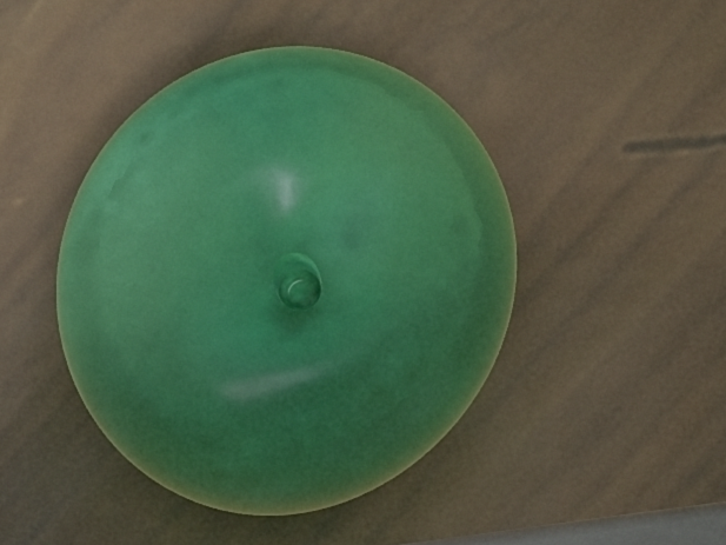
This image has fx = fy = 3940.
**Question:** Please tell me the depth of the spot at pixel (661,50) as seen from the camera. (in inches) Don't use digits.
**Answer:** twenty-six inches

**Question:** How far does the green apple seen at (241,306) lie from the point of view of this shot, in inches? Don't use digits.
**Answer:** twenty-three inches

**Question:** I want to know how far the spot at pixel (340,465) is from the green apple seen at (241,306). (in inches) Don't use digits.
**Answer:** one inch

